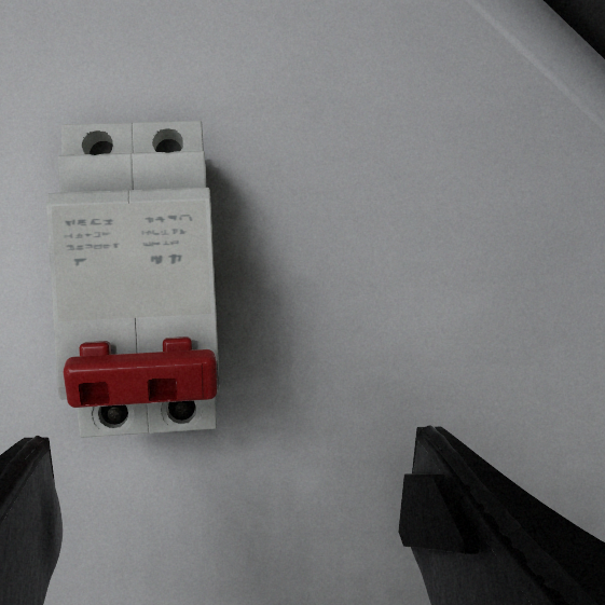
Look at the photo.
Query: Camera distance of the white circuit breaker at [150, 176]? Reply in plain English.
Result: Looking through the camera, the white circuit breaker at [150, 176] is about 15.1 cm away.
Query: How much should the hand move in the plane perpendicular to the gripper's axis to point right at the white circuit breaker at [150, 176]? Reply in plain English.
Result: Before approaching the white circuit breaker at [150, 176], the arm must first move 1.9 cm left and 4.3 cm up.
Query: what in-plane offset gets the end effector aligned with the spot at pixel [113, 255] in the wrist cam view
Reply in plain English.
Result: For the TCP to aim directly at the spot at pixel [113, 255], the required in-plane correction is 2.5 cm left and 3.1 cm up.
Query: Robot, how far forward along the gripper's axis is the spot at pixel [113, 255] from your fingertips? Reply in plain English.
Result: Measured along the approach axis, the fingertips are short of the spot at pixel [113, 255] by 3.2 cm.
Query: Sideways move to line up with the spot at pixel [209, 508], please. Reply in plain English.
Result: The off-center distance of the spot at pixel [209, 508] from the gripper centerline is 0.7 cm left.
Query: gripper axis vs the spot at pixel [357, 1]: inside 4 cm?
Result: No
